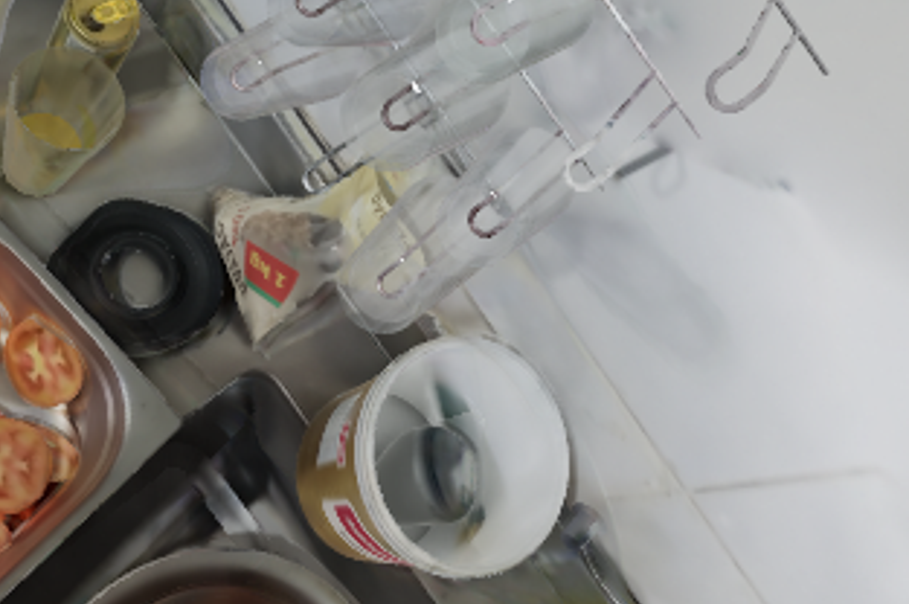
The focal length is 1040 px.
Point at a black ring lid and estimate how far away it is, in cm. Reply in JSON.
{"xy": [106, 230], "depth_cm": 88.6}
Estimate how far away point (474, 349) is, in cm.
84.4
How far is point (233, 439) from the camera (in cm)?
106.0
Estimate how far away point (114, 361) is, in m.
0.777
